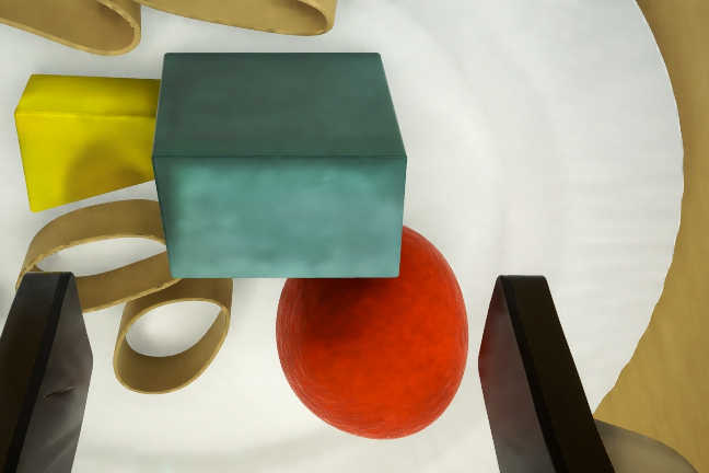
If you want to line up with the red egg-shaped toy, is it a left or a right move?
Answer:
I'm going with right.
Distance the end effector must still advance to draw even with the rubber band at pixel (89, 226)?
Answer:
Estimated 42 millimetres.
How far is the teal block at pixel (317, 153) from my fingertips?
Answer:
23 millimetres away.
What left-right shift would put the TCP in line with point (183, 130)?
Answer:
17 millimetres to the left, more or less.
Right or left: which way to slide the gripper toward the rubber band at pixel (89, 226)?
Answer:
For the rubber band at pixel (89, 226), it's left.
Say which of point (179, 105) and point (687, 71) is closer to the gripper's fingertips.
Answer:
Closest is point (179, 105).
